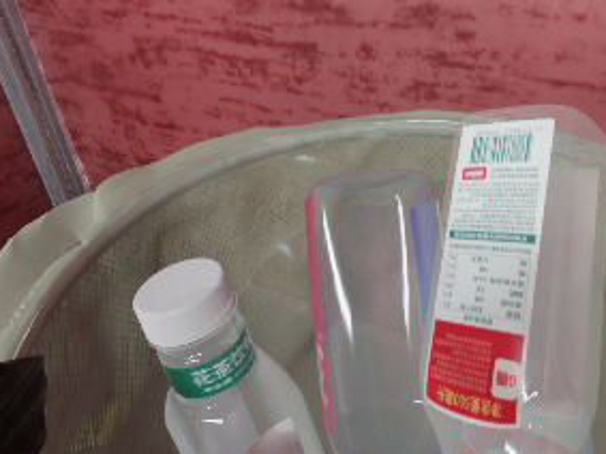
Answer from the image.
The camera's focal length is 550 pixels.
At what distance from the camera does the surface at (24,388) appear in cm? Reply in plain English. The depth is 7.8 cm.
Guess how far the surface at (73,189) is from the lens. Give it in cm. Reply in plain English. Approximately 71.7 cm.
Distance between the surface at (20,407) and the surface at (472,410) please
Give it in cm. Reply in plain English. approx 16.1 cm
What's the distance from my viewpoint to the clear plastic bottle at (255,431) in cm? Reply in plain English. Somewhere near 25.2 cm.
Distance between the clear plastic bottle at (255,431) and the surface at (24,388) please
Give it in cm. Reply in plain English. 18.7 cm
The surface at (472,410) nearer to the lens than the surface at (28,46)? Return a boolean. True
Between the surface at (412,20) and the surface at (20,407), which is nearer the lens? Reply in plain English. The surface at (20,407) is the nearer one.
